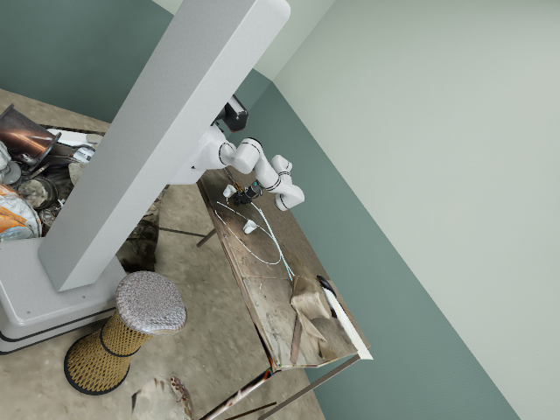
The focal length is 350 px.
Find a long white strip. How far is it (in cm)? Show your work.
Location: (354, 339)
Edges: (323, 287), (367, 358)
Size in pixels = √((367 - 323)² + (358 - 287)²) = 84 px
Actual size ≈ 37.0 cm
Depth = focal length × actual size / size in pixels = 350 × 37.0 / 84 = 154.2 cm
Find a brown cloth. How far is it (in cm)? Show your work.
Location: (305, 307)
Edges: (300, 320), (328, 305)
Size in pixels = √((328 - 300)² + (320 - 305)²) = 32 px
Actual size ≈ 13.4 cm
Depth = focal length × actual size / size in pixels = 350 × 13.4 / 32 = 146.6 cm
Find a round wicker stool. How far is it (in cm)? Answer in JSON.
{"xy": [141, 317], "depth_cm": 134.2}
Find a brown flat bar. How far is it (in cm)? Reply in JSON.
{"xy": [296, 332], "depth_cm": 137.8}
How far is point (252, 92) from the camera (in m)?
3.296
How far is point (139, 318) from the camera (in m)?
1.332
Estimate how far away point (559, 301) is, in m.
1.654
